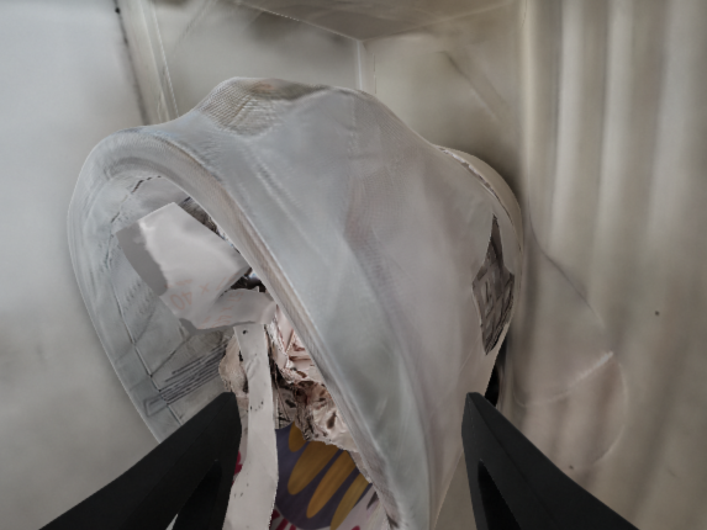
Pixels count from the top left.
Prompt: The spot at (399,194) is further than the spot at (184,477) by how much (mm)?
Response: Looks like 115 mm.

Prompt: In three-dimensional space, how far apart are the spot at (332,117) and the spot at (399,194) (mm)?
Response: Best guess: 45 mm.

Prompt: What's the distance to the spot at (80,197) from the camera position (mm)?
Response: It's 233 mm away.

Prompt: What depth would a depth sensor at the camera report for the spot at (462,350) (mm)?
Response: Somewhere near 177 mm.

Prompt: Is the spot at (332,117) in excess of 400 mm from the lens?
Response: nope

